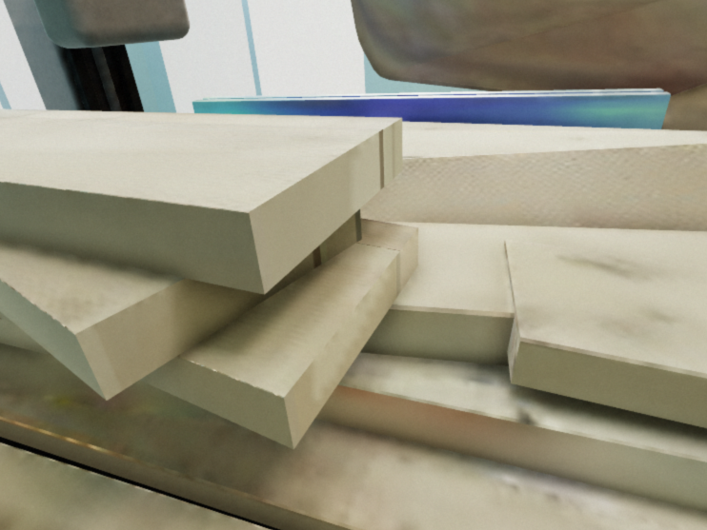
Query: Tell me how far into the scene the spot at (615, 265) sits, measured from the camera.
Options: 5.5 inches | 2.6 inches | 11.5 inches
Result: 5.5 inches
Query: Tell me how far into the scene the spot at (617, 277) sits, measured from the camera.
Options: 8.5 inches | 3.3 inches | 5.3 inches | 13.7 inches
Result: 5.3 inches
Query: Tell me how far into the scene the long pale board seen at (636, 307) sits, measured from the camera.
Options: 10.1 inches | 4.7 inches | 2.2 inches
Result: 4.7 inches
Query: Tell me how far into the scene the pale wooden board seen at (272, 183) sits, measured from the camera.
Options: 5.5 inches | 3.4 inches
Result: 3.4 inches
